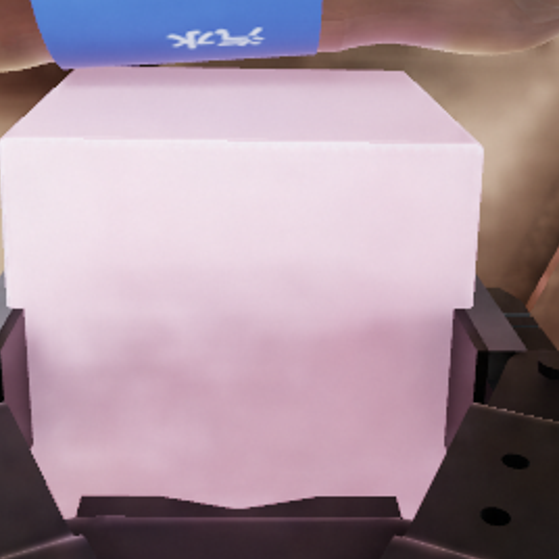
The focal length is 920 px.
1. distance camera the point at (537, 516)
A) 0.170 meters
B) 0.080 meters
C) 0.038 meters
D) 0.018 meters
B) 0.080 meters
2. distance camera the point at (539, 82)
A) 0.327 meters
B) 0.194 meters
B) 0.194 meters
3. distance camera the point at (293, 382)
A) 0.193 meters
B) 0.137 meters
B) 0.137 meters
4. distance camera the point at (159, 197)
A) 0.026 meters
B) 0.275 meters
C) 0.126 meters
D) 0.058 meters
C) 0.126 meters
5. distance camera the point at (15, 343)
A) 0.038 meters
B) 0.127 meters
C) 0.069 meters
B) 0.127 meters
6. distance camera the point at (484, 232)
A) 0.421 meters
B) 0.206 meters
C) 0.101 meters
B) 0.206 meters
